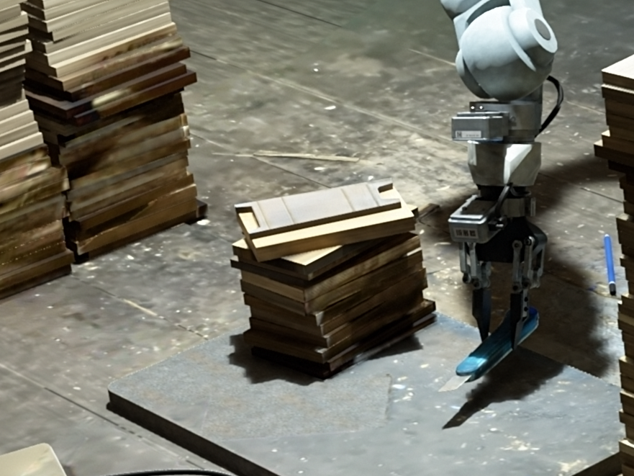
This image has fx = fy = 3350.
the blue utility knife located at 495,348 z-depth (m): 3.45
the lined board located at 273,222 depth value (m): 3.54
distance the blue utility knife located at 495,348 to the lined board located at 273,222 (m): 0.28
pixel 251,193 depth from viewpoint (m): 4.11
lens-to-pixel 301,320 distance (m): 3.54
